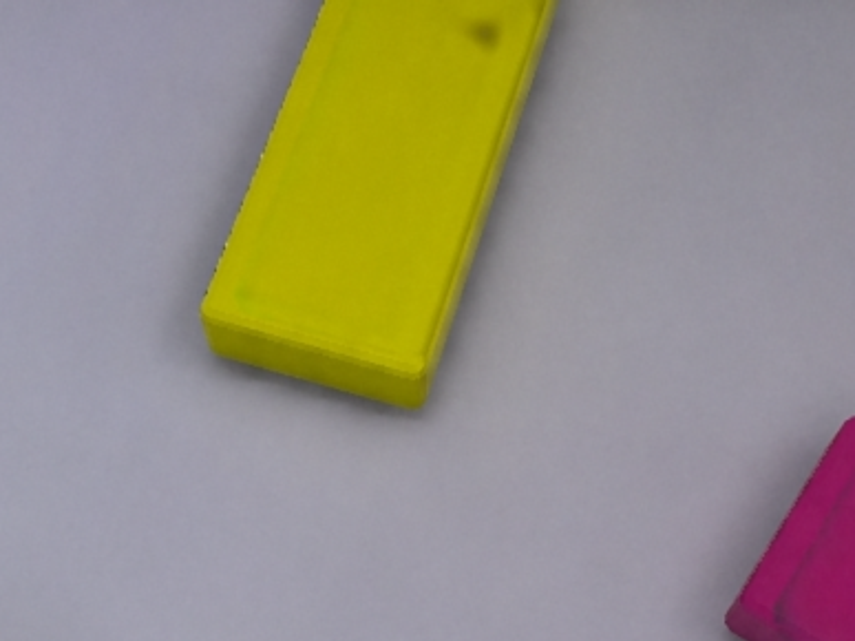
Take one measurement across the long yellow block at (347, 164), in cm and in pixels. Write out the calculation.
Actual size ~ 3.1 cm
Edges: (269, 138), (487, 211)
Size in the image = sqrt((487 - 269)**2 + (211 - 138)**2) = 230 px
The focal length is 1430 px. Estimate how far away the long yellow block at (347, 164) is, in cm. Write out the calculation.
Depth = focal length * actual size / size in the image = 1430 * 3.1 / 230 = 19.3 cm
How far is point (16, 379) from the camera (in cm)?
19.1
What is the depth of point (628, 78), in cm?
20.7
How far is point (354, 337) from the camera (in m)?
0.179
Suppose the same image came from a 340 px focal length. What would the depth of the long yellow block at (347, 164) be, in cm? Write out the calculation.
Depth = focal length * actual size / size in the image = 340 * 3.1 / 230 = 4.6 cm
